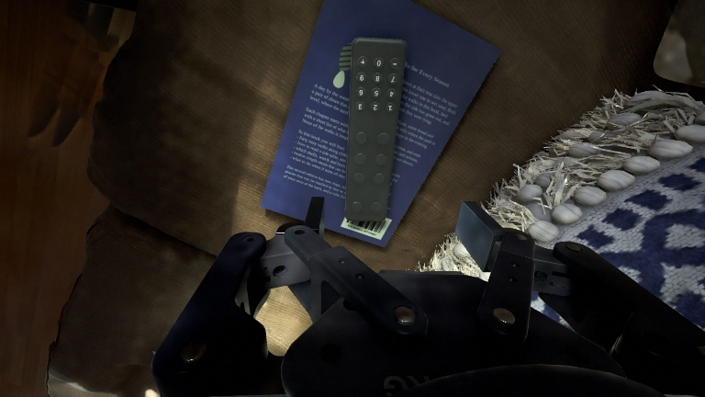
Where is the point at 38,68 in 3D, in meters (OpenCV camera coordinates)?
(-0.800, -0.330, 0.723)

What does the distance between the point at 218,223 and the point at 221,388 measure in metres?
0.307

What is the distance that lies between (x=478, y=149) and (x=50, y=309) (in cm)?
162.5

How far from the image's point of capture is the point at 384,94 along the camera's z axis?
242mm

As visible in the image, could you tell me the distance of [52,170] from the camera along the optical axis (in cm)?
84.8

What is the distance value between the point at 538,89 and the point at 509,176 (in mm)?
91

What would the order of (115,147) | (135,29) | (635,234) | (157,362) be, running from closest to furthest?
1. (157,362)
2. (635,234)
3. (135,29)
4. (115,147)

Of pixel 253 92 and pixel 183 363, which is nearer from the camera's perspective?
pixel 183 363

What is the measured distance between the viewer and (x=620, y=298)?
0.090 meters

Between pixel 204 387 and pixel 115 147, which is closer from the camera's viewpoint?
pixel 204 387

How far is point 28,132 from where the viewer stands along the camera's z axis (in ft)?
2.624

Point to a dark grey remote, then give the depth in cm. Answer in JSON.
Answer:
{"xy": [367, 181], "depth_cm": 28.0}

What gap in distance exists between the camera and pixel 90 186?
34.11 inches

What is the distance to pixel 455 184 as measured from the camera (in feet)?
1.038

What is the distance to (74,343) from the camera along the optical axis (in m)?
0.441

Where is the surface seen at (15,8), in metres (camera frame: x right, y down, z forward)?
(-0.791, -0.445, 0.667)

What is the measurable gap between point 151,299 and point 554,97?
0.540 meters

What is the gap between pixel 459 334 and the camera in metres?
0.074
